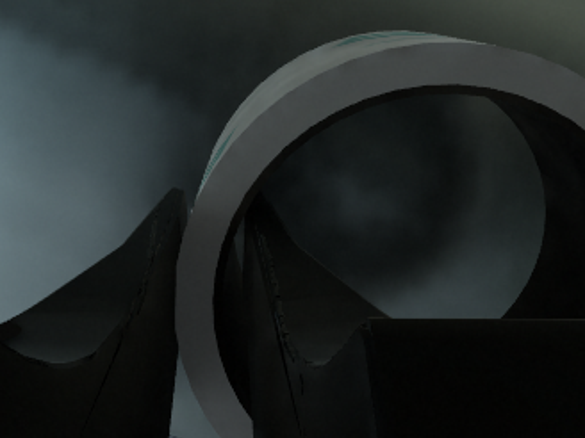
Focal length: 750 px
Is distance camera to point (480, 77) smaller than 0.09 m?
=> no
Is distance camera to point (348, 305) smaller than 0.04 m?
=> no
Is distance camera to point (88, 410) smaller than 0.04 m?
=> no
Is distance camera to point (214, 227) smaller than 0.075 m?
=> no
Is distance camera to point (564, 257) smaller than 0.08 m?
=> no
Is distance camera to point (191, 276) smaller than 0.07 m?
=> no
